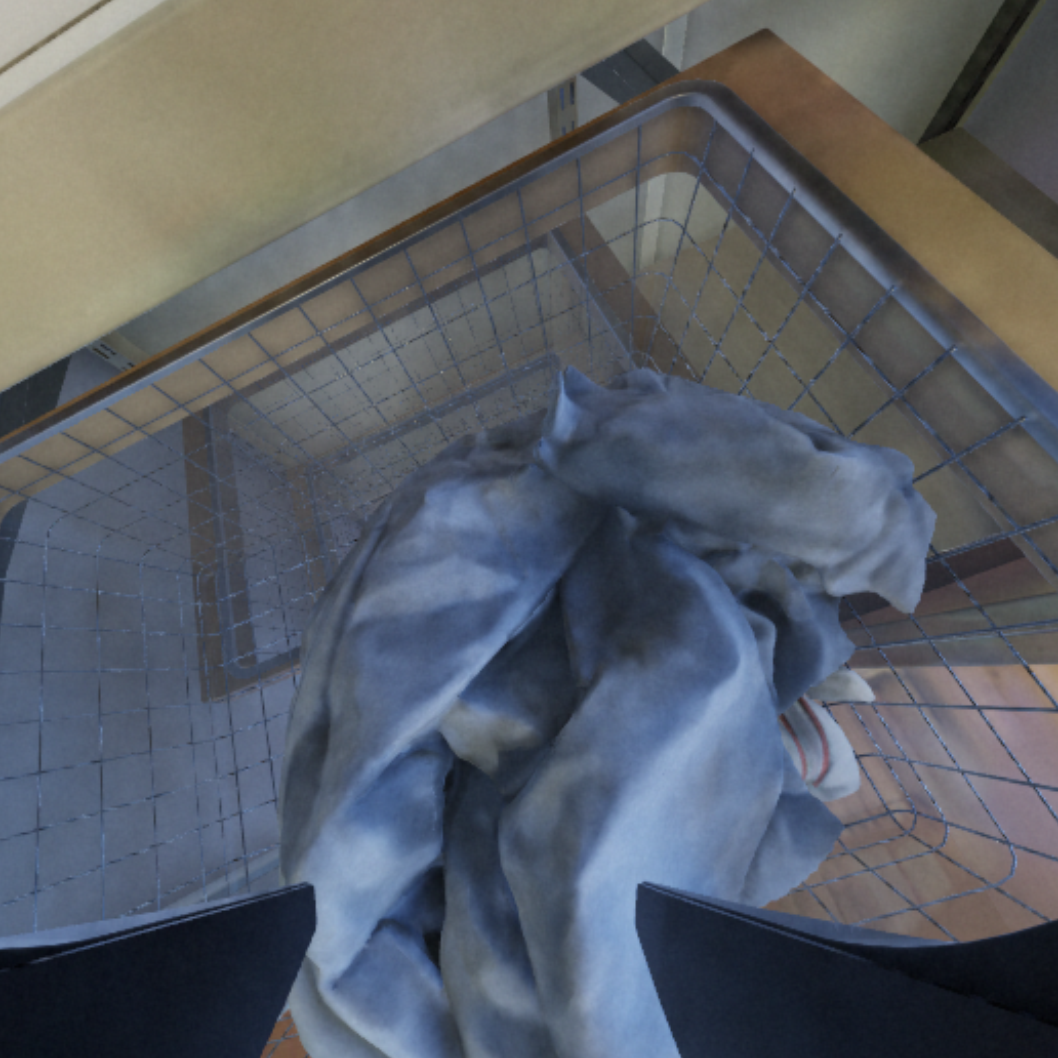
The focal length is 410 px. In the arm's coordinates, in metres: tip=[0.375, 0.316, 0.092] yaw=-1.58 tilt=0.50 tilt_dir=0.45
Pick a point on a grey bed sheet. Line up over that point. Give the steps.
Grey bed sheet: at (458, 749)
Spot straight below the gripper: (515, 829)
Gap right in the image ≈ -0.029 m
Gap up in the image ≈ 0.021 m
Image right, in the arm's axes = (cos(yaw), sin(yaw)) = (cos(-1.58), sin(-1.58)) = (-0.009, -1.000)
Image up, in the arm's axes = (-sin(yaw), cos(yaw)) = (1.000, -0.009)
Move = gap right × image right + gap up × image up = -0.029 × (-0.009, -1.000) + 0.021 × (1.000, -0.009) = (0.021, 0.029) m
New position = tip + move = (0.375, 0.316) + (0.021, 0.029) = (0.396, 0.345) m
Distance to move = √(0.021² + 0.029²) = 0.036 m
Lined up before moving (within 0.02 m)? 0.036 ≥ 0.02, so no
